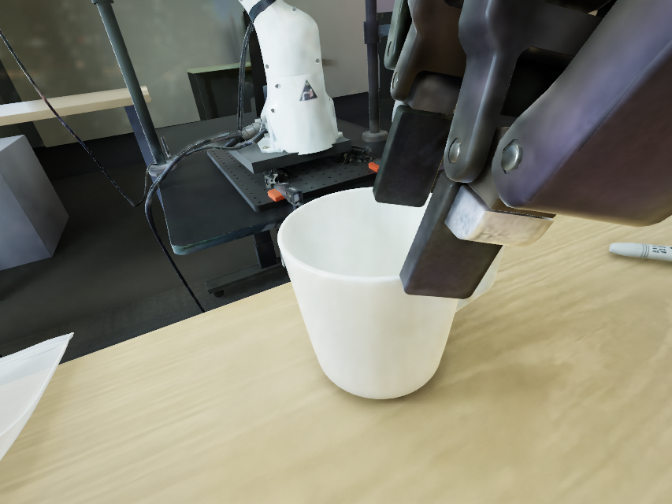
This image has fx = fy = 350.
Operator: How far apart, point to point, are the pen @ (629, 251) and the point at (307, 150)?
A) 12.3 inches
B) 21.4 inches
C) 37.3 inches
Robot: B
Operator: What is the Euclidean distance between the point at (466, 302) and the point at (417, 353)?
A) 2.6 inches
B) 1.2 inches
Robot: A
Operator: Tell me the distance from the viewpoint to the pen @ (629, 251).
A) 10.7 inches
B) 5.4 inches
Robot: A
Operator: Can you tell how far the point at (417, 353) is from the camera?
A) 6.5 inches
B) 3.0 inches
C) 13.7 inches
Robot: A
